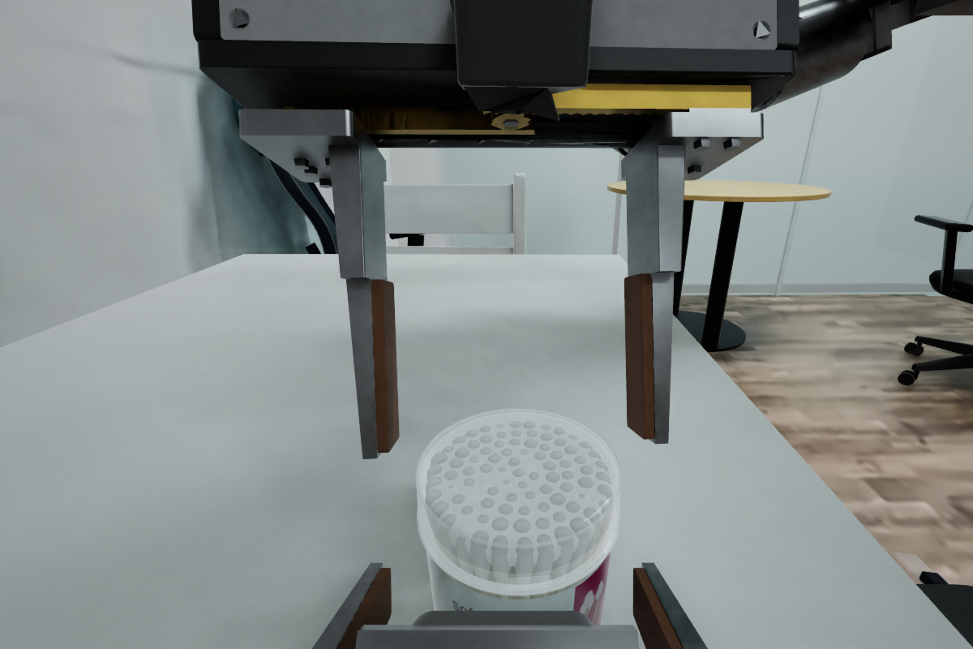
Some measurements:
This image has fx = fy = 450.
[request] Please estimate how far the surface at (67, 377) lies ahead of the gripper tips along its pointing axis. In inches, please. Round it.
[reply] 8
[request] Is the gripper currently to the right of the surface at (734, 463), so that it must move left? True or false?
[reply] False.
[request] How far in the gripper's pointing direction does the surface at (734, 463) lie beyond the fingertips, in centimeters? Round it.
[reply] 11
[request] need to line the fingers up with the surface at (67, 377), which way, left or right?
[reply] left
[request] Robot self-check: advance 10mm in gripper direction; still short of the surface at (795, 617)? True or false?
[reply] True.
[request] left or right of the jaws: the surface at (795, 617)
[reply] right
